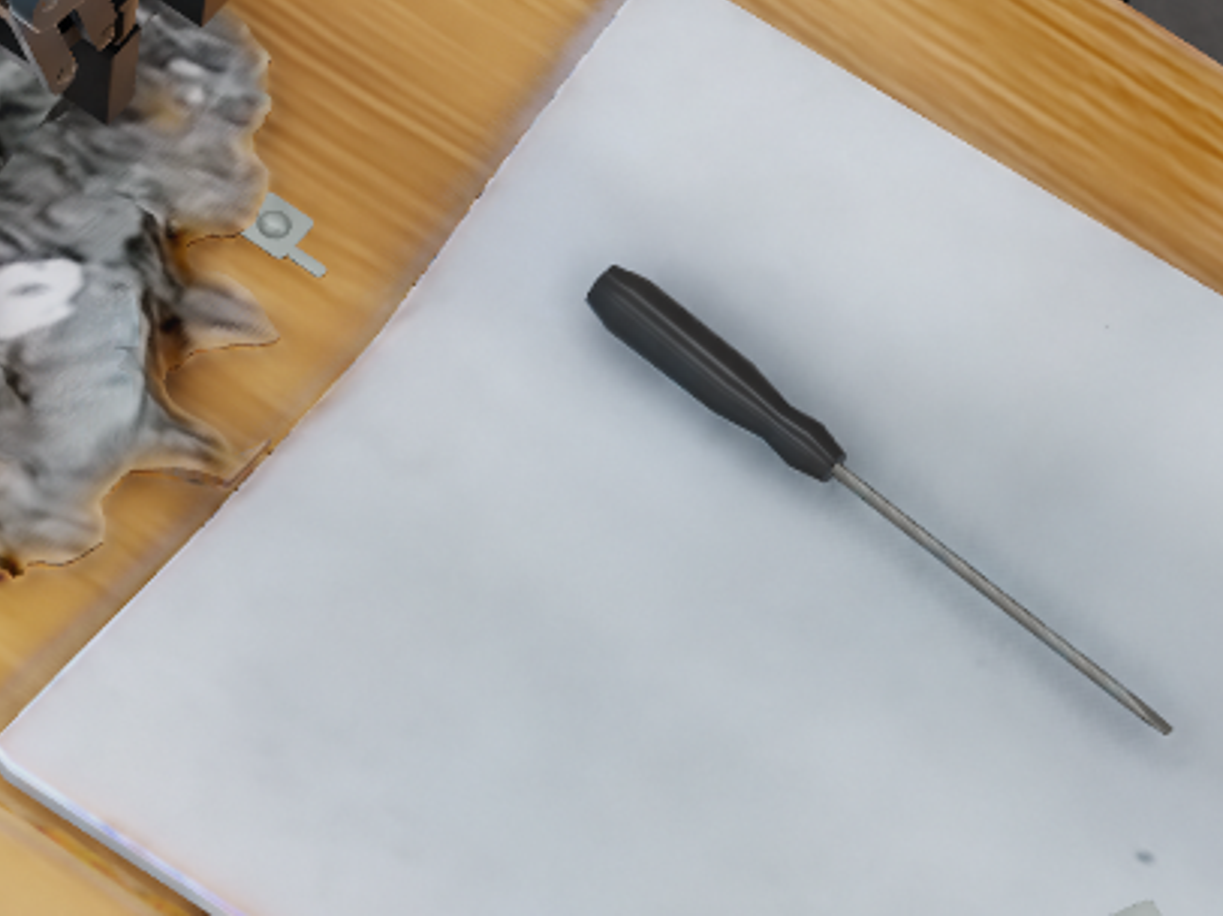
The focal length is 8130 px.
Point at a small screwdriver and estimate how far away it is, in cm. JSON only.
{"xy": [715, 378], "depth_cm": 128.8}
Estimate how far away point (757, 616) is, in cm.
127.3
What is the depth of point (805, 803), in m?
1.25
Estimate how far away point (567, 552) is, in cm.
127.7
